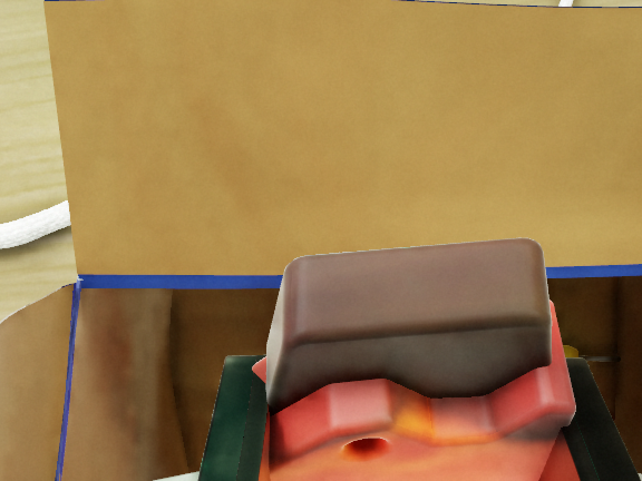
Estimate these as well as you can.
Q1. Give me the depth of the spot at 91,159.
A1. About 26.8 centimetres from the camera.

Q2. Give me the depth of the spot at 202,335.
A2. About 53.3 centimetres from the camera.

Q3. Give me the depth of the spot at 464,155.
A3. About 27.6 centimetres from the camera.

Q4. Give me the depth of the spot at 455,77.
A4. About 26.0 centimetres from the camera.

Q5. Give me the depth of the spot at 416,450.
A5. About 13.0 centimetres from the camera.

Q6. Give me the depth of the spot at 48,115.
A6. About 53.0 centimetres from the camera.

